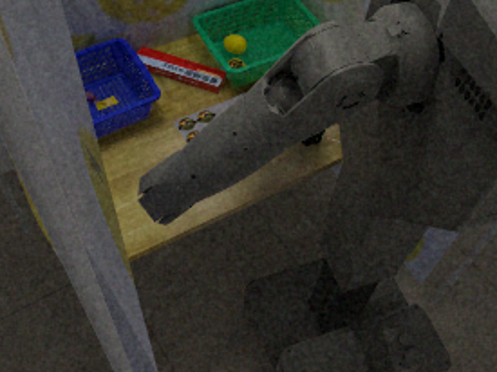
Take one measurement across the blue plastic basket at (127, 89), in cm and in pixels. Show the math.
Physical size ≈ 25.4 cm
Opposite edges: (102, 43), (132, 124)
Size in pixels = √((132 − 102)² + (124 − 43)²) = 86 px
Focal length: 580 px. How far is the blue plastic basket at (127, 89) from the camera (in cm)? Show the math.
Distance from the camera = focal length × physical size ÷ size in pixels = 580 × 25.4 ÷ 86 = 171.3 cm
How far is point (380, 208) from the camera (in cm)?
112.8
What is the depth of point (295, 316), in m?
1.849
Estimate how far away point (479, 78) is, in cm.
69.0
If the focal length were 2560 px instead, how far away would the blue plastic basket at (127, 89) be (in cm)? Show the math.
Distance from the camera = focal length × physical size ÷ size in pixels = 2560 × 25.4 ÷ 86 = 756.1 cm
